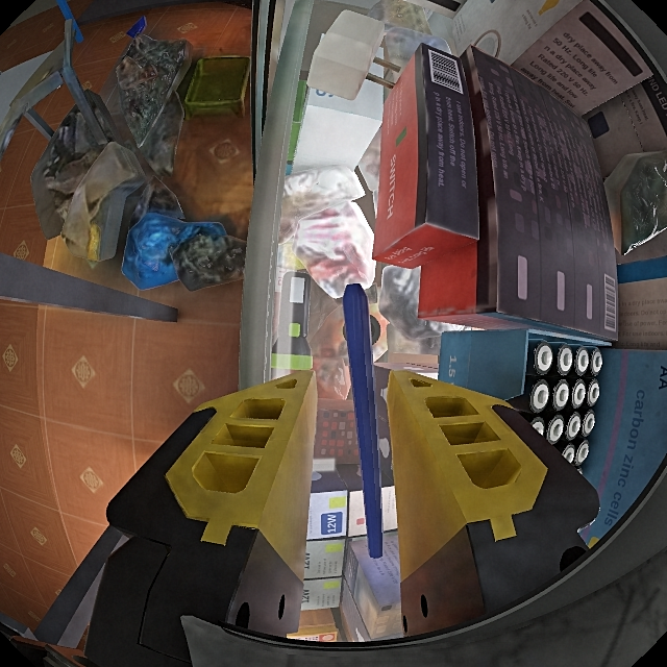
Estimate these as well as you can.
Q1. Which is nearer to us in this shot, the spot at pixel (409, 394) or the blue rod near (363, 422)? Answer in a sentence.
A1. For the spot at pixel (409, 394) versus the blue rod near (363, 422), closer to the camera is the spot at pixel (409, 394).

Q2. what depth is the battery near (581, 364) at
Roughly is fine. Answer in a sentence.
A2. The battery near (581, 364) appears at a camera distance of 10 centimeters.

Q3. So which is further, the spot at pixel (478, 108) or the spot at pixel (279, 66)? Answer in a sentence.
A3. Comparing the spot at pixel (279, 66) and the spot at pixel (478, 108), the more distant object is the spot at pixel (279, 66).

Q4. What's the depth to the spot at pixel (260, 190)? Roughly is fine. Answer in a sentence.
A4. The distance between the camera and the spot at pixel (260, 190) comes out to 13 centimeters.

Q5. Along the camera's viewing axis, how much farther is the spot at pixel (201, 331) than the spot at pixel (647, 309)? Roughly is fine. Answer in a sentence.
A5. Depth-wise, the spot at pixel (201, 331) exceeds the spot at pixel (647, 309) by 79 centimeters.

